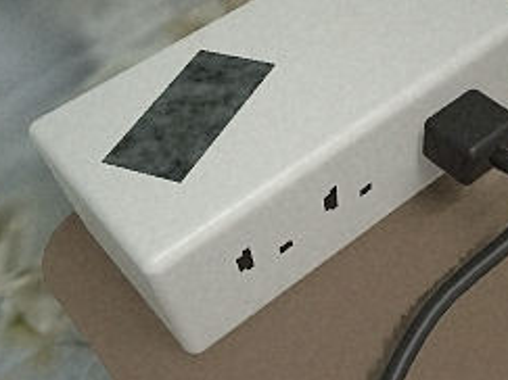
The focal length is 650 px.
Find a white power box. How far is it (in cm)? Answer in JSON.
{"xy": [239, 188], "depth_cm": 16.1}
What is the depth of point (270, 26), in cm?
19.5
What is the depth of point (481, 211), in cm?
21.4
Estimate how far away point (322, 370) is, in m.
0.187
